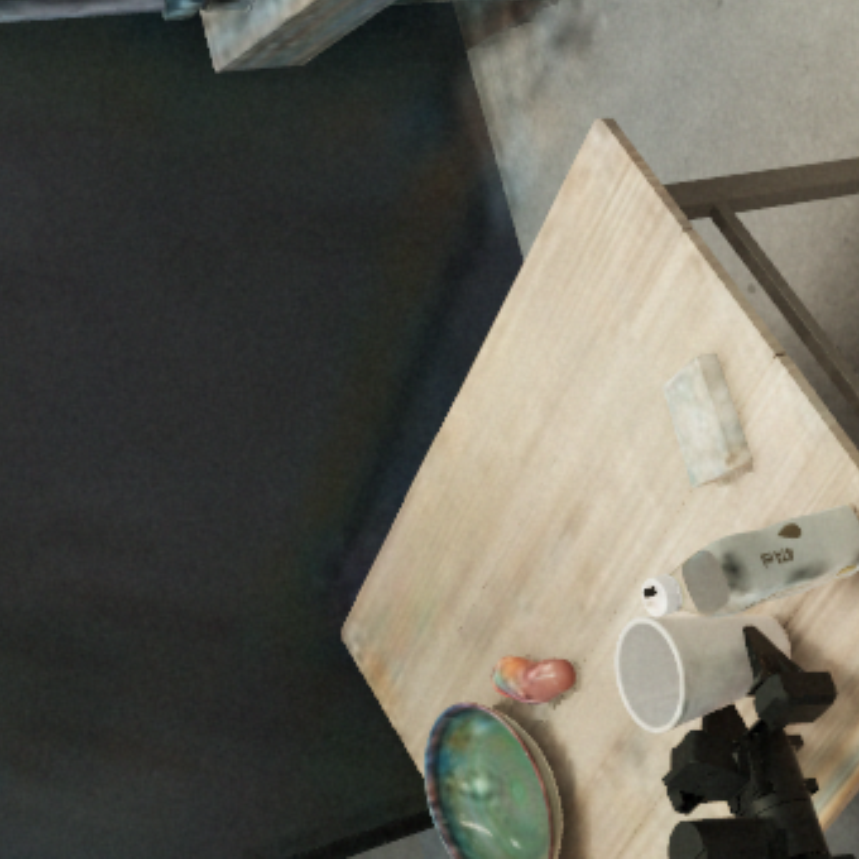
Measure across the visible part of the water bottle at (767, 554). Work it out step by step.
True size ~ 6.1 cm
Endpoints: (759, 528), (782, 598)
Size in pixels = sqrt((782 - 759)**2 + (598 - 528)**2) = 74 px
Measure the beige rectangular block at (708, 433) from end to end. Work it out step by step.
True size ~ 10.4 cm
Endpoints: (686, 364), (723, 477)
Size in pixels = sqrt((723 - 686)**2 + (477 - 364)**2) = 119 px
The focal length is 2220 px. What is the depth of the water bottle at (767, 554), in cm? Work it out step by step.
Distance from the camera = focal length * true size / size in pixels = 2220 * 6.1 / 74 = 183.0 cm
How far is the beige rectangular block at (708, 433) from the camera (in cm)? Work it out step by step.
Distance from the camera = focal length * true size / size in pixels = 2220 * 10.4 / 119 = 194.0 cm
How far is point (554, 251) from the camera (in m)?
2.083
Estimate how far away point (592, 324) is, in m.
2.059
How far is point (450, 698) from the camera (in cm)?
235.7
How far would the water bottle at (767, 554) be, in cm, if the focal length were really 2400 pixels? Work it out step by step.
Distance from the camera = focal length * true size / size in pixels = 2400 * 6.1 / 74 = 197.8 cm
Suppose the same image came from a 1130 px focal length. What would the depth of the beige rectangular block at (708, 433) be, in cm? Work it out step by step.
Distance from the camera = focal length * true size / size in pixels = 1130 * 10.4 / 119 = 98.8 cm
